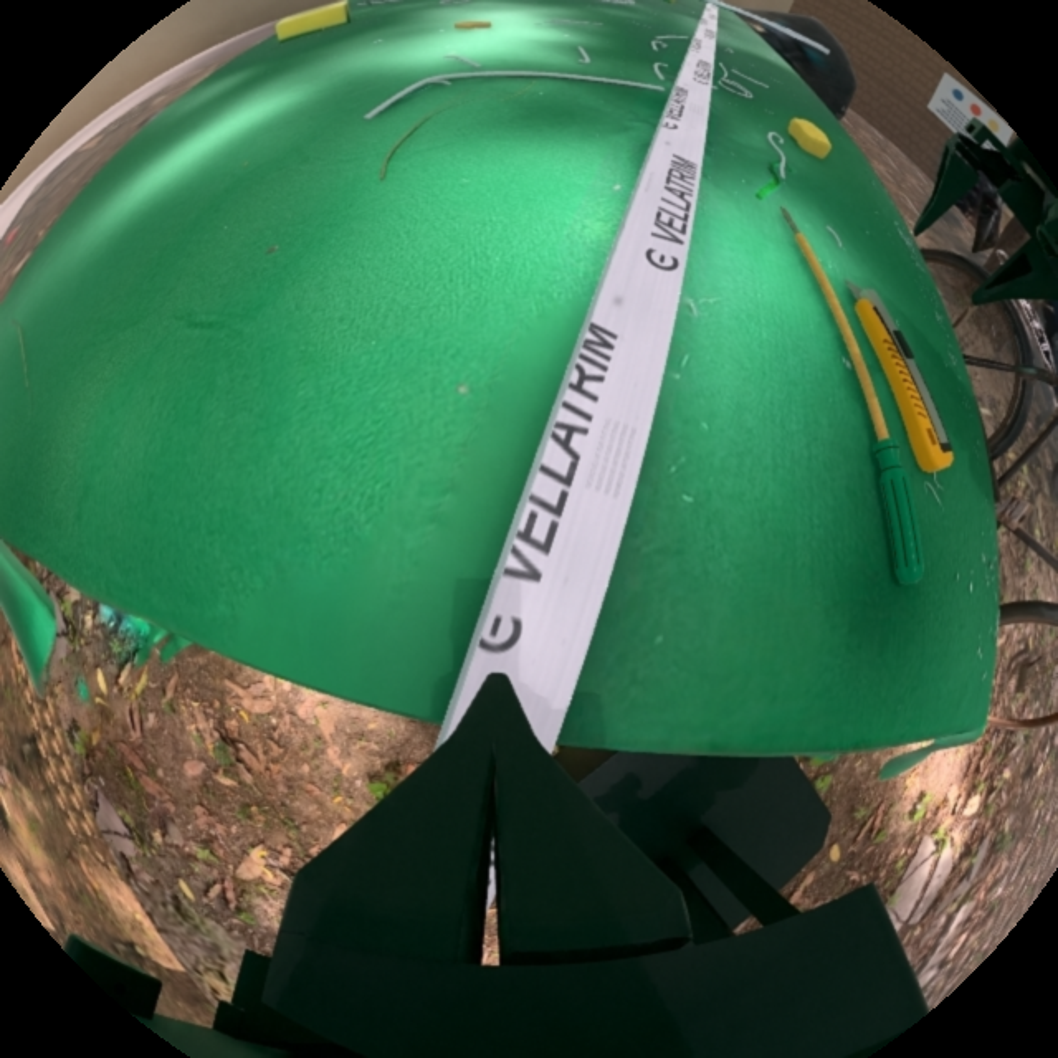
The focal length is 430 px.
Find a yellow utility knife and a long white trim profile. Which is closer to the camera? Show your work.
Yellow utility knife: pixel (939, 452), depth: about 19.4 cm
Long white trim profile: pixel (595, 435), depth: about 16.1 cm
Compare the depths: 16.1 < 19.4
Answer: long white trim profile
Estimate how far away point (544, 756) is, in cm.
6.5
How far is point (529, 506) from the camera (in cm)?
15.4
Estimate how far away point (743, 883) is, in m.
0.46
